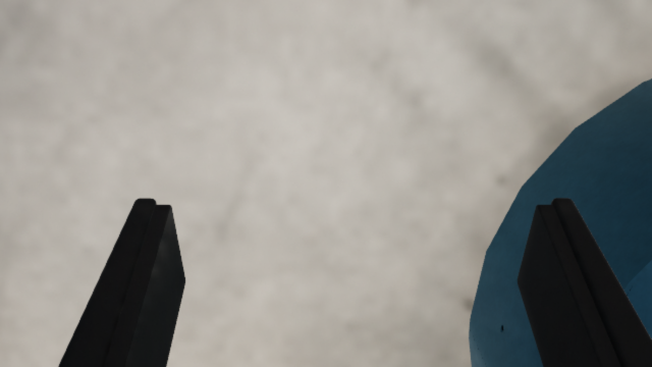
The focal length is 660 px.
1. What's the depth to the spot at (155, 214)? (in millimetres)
roughly 127 mm
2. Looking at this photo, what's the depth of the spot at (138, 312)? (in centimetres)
roughly 10.7 cm
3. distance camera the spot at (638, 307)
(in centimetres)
roughly 39.6 cm
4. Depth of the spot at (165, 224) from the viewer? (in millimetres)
roughly 125 mm
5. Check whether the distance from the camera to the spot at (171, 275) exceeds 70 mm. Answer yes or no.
yes
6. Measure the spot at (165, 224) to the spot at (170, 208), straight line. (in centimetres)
roughly 0.5 cm
